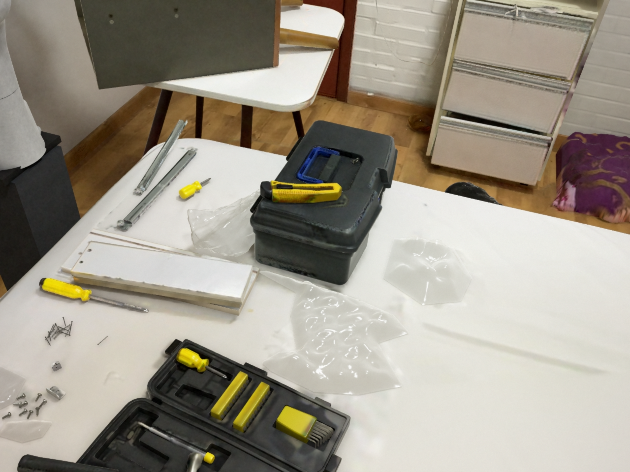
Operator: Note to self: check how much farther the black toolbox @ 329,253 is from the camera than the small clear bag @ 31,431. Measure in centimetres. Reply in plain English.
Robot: From the viewpoint, the black toolbox @ 329,253 is farther than the small clear bag @ 31,431 by approximately 20.8 centimetres.
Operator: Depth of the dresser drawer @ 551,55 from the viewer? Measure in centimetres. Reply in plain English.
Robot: Relative to the camera, the dresser drawer @ 551,55 sits at a depth of 208.2 centimetres.
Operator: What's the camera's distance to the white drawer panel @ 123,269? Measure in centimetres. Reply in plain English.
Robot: The z-distance from the camera to the white drawer panel @ 123,269 is 101.5 centimetres.
